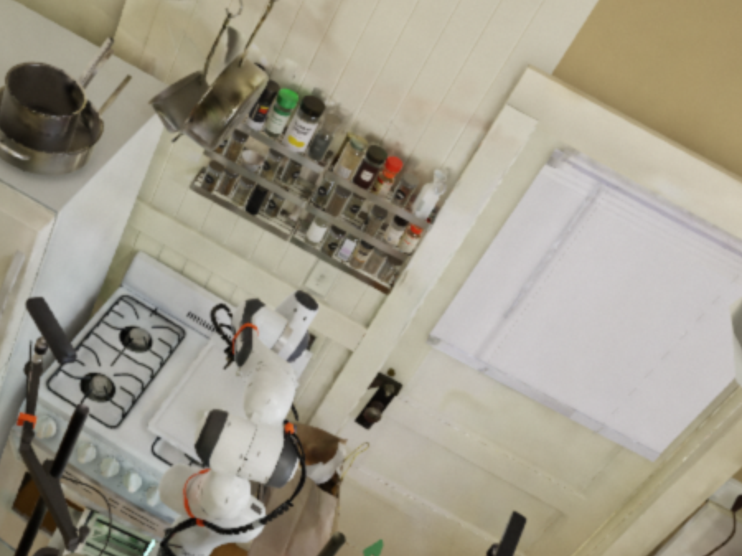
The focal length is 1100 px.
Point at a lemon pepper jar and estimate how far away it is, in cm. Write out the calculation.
Position in the image: (309, 116)
Opposite edges: (291, 149), (317, 97)
Size in pixels = √((317 - 291)² + (149 - 97)²) = 58 px
Actual size ≈ 15.3 cm
Depth = focal length × actual size / size in pixels = 1100 × 15.3 / 58 = 290.2 cm
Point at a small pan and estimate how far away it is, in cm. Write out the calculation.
Position in the image: (51, 93)
Opposite edges: (11, 67), (87, 100)
Size in pixels = √((87 - 11)² + (100 - 67)²) = 83 px
Actual size ≈ 18.1 cm
Depth = focal length × actual size / size in pixels = 1100 × 18.1 / 83 = 239.9 cm
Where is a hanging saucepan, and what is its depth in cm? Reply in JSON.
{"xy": [177, 106], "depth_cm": 262.9}
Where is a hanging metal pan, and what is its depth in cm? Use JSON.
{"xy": [208, 129], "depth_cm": 254.9}
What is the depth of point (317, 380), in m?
3.363
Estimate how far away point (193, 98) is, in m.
2.632
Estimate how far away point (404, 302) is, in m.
3.061
